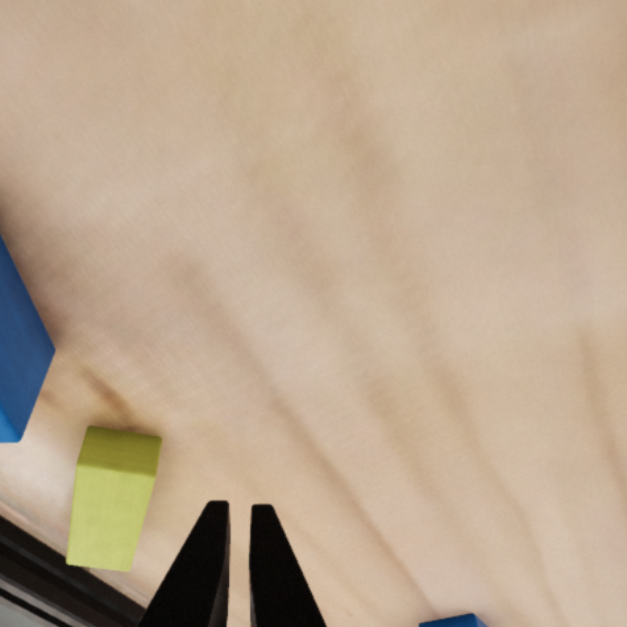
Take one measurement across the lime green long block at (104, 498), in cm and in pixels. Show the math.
Actual size ≈ 2.4 cm
Opposite edges: (74, 493), (147, 506)
Size in the image = √((147 - 74)² + (506 - 493)²) = 74 px
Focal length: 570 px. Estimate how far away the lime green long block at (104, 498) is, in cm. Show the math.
Distance from the camera = focal length · actual size / size in the image = 570 · 2.4 / 74 = 18.5 cm
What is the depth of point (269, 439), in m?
0.194
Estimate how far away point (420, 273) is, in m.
0.146
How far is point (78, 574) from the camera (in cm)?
25.6
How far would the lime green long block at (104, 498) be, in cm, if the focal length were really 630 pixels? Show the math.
Distance from the camera = focal length · actual size / size in the image = 630 · 2.4 / 74 = 20.4 cm
